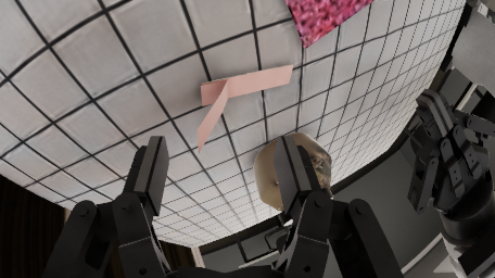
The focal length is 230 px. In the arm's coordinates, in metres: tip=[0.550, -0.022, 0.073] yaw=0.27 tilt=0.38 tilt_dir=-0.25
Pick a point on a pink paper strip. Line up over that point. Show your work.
Pink paper strip: at (235, 88)
Where the gripper would land: (210, 122)
Offset right in the image ≈ 0.028 m
Offset up in the image ≈ -0.005 m, after correcting for the viewing angle (in raw pixels, the point is above the landing spot)
Image right, in the arm's axes = (cos(yaw), sin(yaw)) = (cos(0.27), sin(0.27)) = (0.964, 0.267)
Image up, in the arm's axes = (-sin(yaw), cos(yaw)) = (-0.267, 0.964)
Move = offset right × image right + offset up × image up = 0.028 × (0.964, 0.267) + (-0.005) × (-0.267, 0.964) = (0.028, 0.003) m
New position = tip + move = (0.550, -0.022) + (0.028, 0.003) = (0.578, -0.019) m
Length of the move = √(0.028² + 0.003²) = 0.028 m
Already lined up (within 0.02 m)? 0.028 ≥ 0.02, so no
